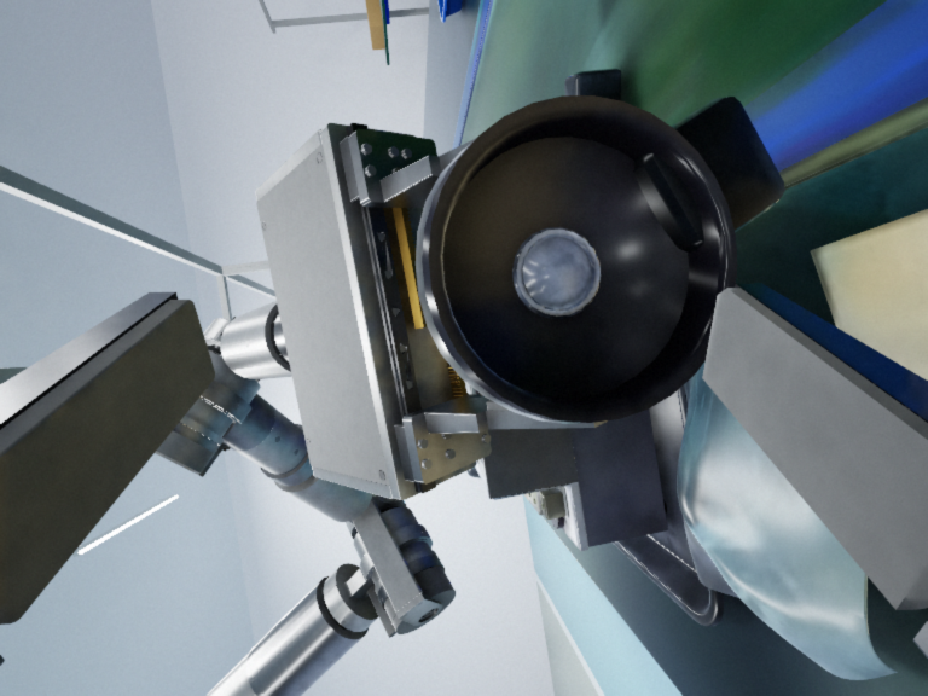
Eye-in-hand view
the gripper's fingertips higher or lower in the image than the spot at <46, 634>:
higher
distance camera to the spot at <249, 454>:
0.387m
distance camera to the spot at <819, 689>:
0.270m
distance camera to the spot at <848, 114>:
0.199m
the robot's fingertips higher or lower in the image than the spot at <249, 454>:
higher
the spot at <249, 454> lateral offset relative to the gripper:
0.168m to the left
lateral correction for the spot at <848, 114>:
0.163m to the right
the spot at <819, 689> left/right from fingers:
0.202m to the right
